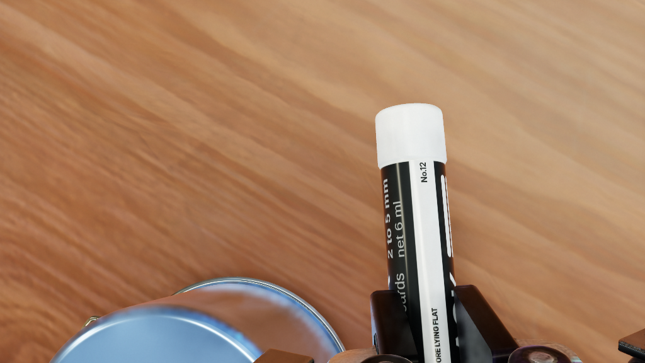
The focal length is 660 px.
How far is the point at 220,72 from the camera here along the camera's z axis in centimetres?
26.4

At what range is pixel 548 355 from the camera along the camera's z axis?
0.409 ft

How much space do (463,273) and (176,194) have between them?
4.59 inches

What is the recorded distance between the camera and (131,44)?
0.896ft

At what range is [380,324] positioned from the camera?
0.147 m

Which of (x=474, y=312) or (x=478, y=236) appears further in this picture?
(x=478, y=236)

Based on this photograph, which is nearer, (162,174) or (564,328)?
(564,328)

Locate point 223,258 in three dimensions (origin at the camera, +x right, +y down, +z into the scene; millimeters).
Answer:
(-39, 30, 259)

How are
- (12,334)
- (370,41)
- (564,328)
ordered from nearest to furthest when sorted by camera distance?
(564,328)
(370,41)
(12,334)

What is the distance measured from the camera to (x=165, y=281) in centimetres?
26.3

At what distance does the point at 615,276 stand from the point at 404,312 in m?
0.114

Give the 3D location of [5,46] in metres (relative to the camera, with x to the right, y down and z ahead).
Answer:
(-0.138, -0.059, 0.285)

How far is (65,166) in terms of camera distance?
27.5 centimetres

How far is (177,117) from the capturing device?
267 mm

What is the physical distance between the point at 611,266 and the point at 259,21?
0.161 meters

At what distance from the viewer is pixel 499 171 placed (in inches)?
9.44

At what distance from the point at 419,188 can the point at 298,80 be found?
0.351 ft
